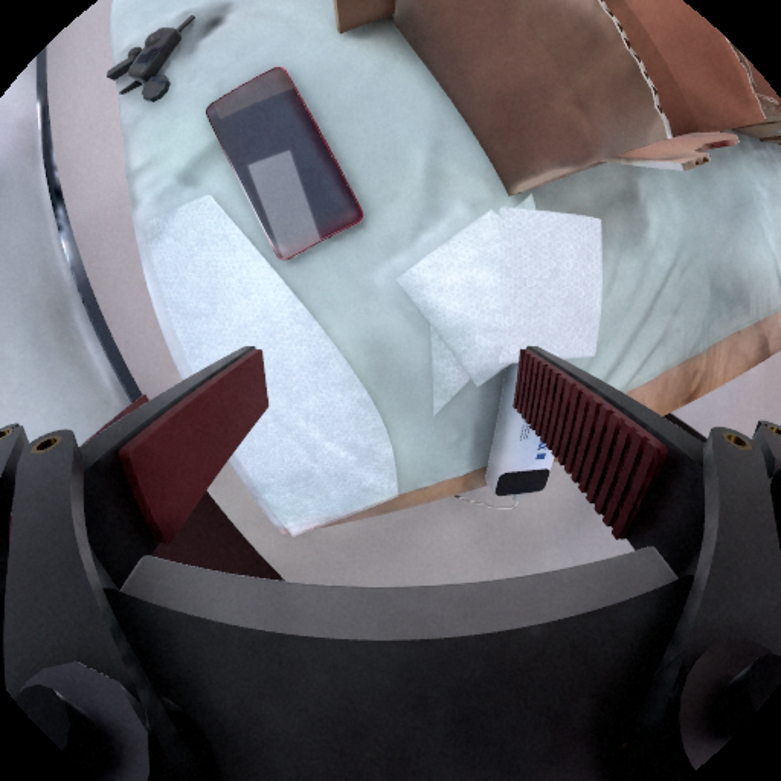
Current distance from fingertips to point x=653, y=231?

13.9 in.

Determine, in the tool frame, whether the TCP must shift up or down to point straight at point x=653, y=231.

Up.

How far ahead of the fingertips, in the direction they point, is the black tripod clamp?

5.2 in.

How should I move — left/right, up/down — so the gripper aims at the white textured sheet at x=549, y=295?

5.2 in right and 0.9 in up.

